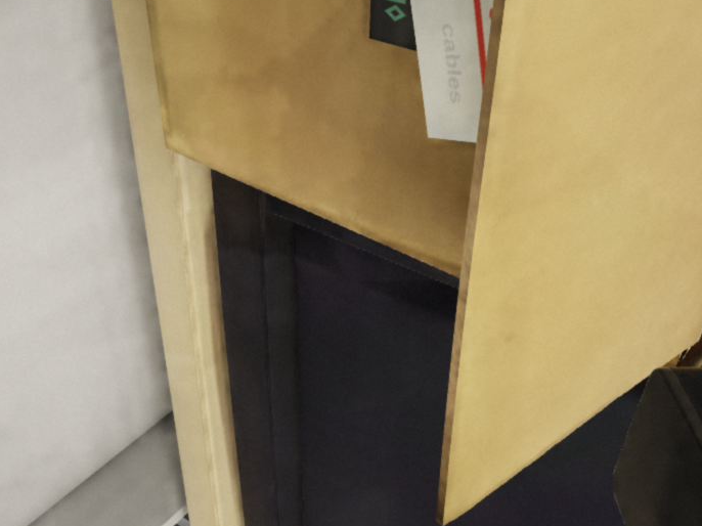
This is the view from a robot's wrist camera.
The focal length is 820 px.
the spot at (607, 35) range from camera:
147 mm.
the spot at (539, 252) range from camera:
167 mm.
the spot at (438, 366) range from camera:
451 mm.
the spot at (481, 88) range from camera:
259 mm.
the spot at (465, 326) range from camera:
161 mm.
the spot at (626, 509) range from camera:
101 mm.
